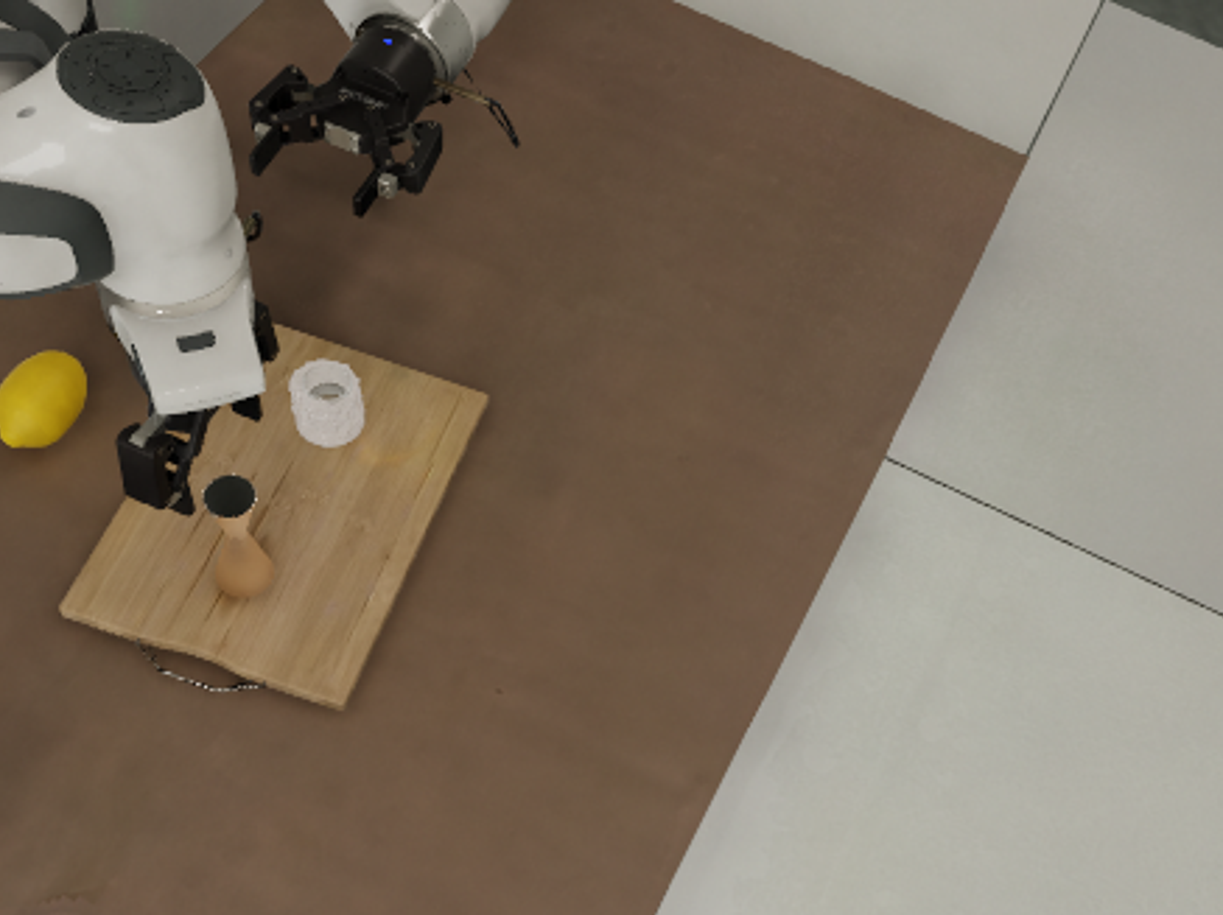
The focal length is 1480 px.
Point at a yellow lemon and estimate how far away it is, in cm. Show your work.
Location: (54, 407)
Opposite edges: (1, 439), (78, 362)
Span in pixels = sqrt((78 - 1)^2 + (439 - 362)^2) = 109 px
Physical span: about 8.9 cm
Distance = focal length * physical span / span in pixels = 1480 * 8.9 / 109 = 120.8 cm
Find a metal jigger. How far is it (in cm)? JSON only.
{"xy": [236, 507], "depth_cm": 114.5}
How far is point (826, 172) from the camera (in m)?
1.57
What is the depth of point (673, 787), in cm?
118.4
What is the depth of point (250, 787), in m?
1.13
